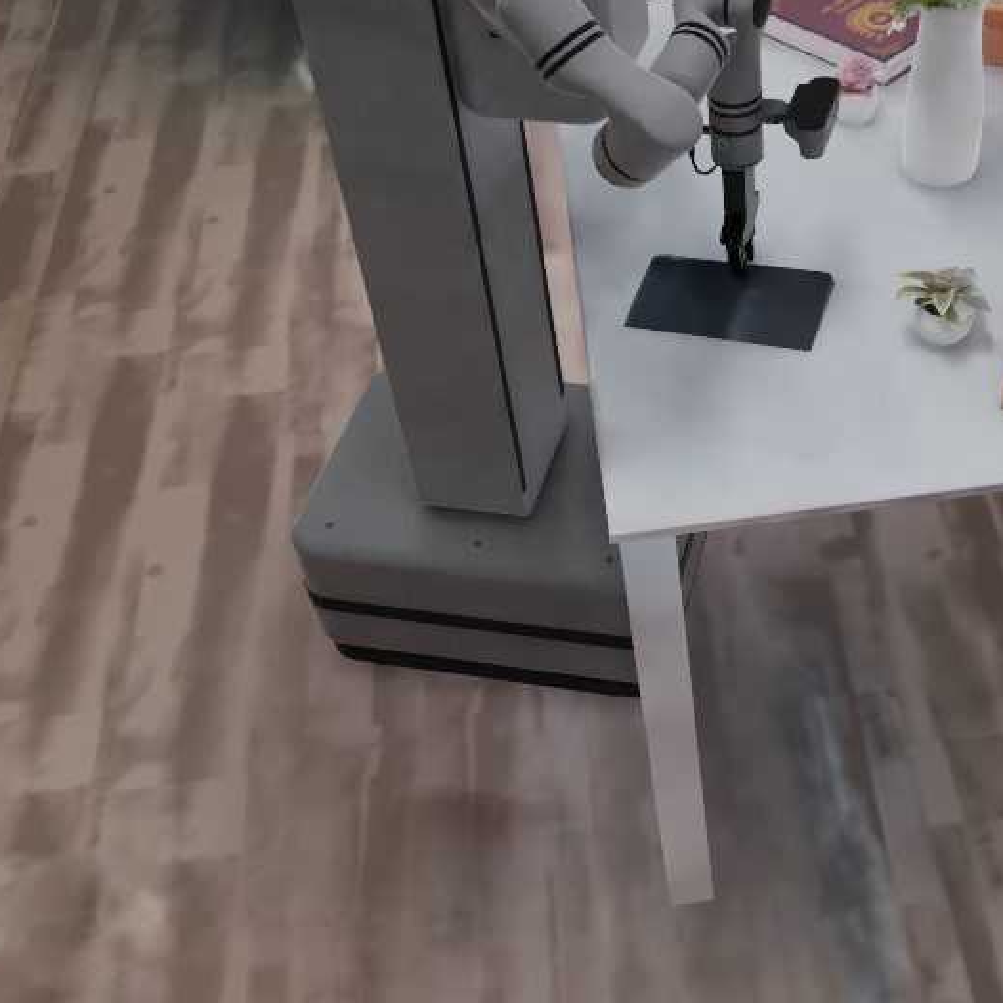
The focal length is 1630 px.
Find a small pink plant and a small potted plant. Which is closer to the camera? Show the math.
Small pink plant: at (864, 98), depth ≈ 202.1 cm
Small potted plant: at (938, 310), depth ≈ 167.5 cm
Compare the depths: 167.5 < 202.1
Closer to the camera: small potted plant
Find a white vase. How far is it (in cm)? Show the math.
Location: (940, 134)
Edge pixels: (907, 90), (983, 96)
Size in pixels = √((983 − 907)² + (96 − 90)²) = 76 px
Physical size ≈ 8.8 cm
Distance from the camera = focal length × physical size ÷ size in pixels = 1630 × 8.8 ÷ 76 = 188.7 cm
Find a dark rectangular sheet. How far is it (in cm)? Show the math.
Location: (702, 300)
Edge pixels: (640, 288), (824, 312)
Size in pixels = √((824 − 640)² + (312 − 288)²) = 186 px
Physical size ≈ 21.1 cm
Distance from the camera = focal length × physical size ÷ size in pixels = 1630 × 21.1 ÷ 186 = 184.9 cm
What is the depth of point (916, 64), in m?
1.867
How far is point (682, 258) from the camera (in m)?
1.868
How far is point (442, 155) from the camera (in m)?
1.818
